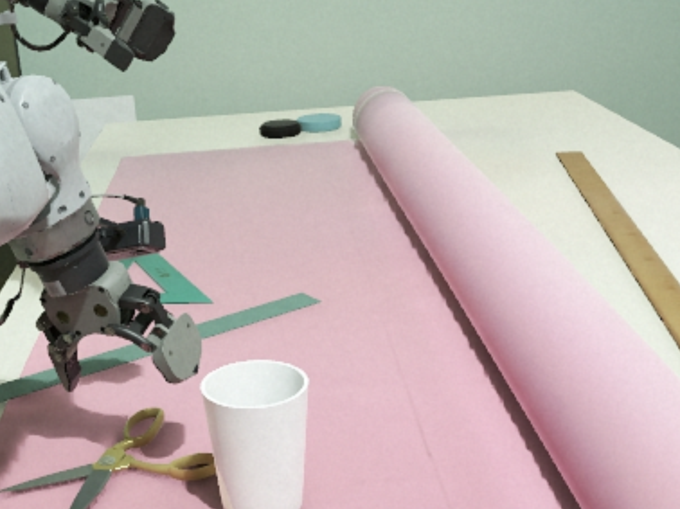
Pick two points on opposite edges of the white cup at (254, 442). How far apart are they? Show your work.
True span ≈ 7.3 cm
Endpoints: (210, 442), (305, 442)
Span in pixels = 305 - 210 = 95 px
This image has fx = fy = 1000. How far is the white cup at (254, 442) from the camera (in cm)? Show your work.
Distance from the camera = focal length · true span / span in pixels = 1000 · 7.3 / 95 = 76.8 cm
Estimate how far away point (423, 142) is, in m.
1.529
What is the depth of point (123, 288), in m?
0.813
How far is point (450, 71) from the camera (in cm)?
235.6
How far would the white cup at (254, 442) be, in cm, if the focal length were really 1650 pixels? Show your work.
Distance from the camera = focal length · true span / span in pixels = 1650 · 7.3 / 95 = 126.8 cm
